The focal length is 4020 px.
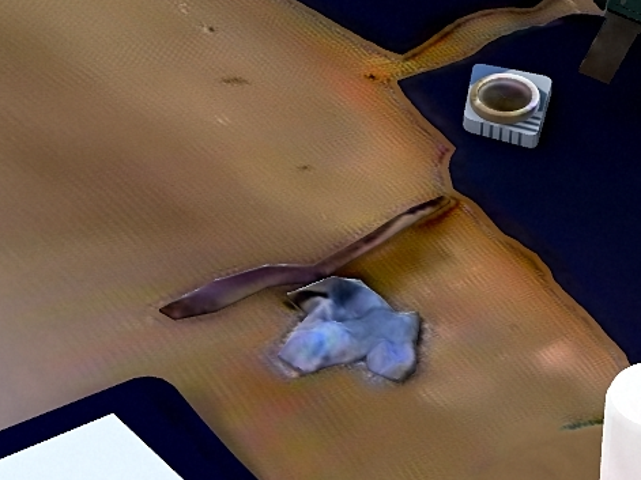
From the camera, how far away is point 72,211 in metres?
2.969

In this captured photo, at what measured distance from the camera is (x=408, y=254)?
2937 mm

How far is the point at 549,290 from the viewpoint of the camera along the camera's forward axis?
2909 millimetres

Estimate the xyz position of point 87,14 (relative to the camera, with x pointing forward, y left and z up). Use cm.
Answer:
(315.2, 18.2, 17.7)

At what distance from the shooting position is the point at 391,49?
3120 mm

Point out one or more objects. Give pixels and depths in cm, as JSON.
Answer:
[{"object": "small tape roll", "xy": [500, 106], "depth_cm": 303.4}, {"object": "crumpled rag", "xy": [381, 335], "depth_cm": 285.8}, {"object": "dark navy rectangular slab", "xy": [128, 401], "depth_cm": 276.8}]

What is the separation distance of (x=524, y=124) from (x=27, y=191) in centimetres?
37.6

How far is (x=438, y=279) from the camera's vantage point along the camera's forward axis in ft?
9.570

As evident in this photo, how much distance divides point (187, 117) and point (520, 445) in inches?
17.00

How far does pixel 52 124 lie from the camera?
119.96 inches

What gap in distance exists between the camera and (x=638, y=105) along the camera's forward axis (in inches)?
120.72

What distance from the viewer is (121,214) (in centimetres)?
296.8

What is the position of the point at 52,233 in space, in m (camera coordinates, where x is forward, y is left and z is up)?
(2.950, 0.196, 0.005)
